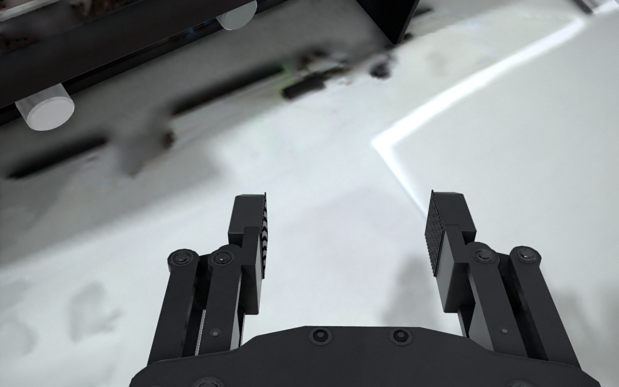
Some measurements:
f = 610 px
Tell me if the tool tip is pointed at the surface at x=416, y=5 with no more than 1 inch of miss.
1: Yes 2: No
2
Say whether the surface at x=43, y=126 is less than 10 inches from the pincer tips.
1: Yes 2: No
1
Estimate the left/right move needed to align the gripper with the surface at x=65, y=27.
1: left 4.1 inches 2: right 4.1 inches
1
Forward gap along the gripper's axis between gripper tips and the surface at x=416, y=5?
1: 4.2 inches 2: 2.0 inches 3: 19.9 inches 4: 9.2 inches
4
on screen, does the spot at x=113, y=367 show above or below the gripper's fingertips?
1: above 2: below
2
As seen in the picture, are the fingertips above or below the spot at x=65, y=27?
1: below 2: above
1
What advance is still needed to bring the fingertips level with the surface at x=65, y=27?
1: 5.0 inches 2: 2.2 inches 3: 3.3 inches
3
